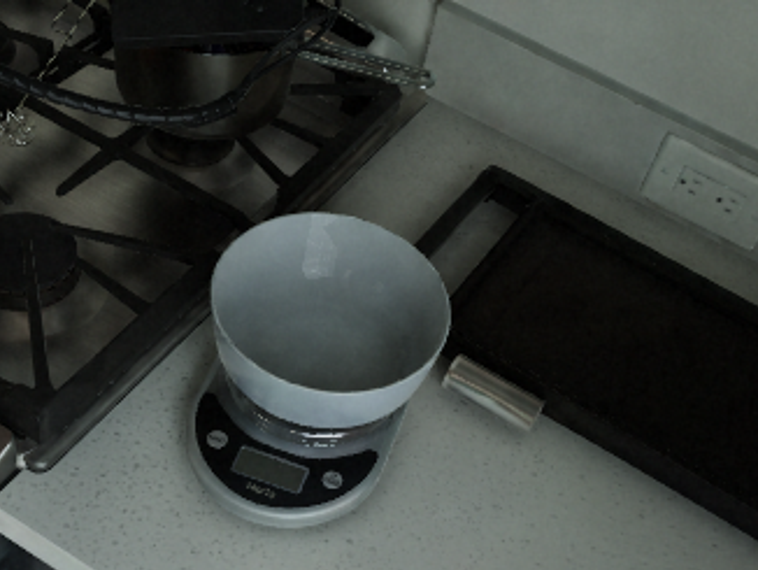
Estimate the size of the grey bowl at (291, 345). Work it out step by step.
Actual size ≈ 18.0 cm
Edge pixels: (211, 319), (451, 319)
Size in pixels = 451 − 211 = 240 px
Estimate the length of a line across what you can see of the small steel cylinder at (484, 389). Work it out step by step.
Actual size ≈ 8.1 cm
Edge pixels: (449, 369), (536, 419)
Size in pixels = √((536 − 449)² + (419 − 369)²) = 100 px
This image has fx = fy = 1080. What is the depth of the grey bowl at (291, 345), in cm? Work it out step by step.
Distance = focal length × actual size / size in pixels = 1080 × 18.0 / 240 = 81.0 cm
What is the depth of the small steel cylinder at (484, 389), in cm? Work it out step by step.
Distance = focal length × actual size / size in pixels = 1080 × 8.1 / 100 = 87.5 cm
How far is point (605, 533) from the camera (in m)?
0.833
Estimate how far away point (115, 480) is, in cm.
78.4
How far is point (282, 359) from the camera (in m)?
0.826
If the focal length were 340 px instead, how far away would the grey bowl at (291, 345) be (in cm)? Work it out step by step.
Distance = focal length × actual size / size in pixels = 340 × 18.0 / 240 = 25.5 cm
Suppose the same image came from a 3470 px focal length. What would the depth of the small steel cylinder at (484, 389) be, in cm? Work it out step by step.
Distance = focal length × actual size / size in pixels = 3470 × 8.1 / 100 = 281.1 cm
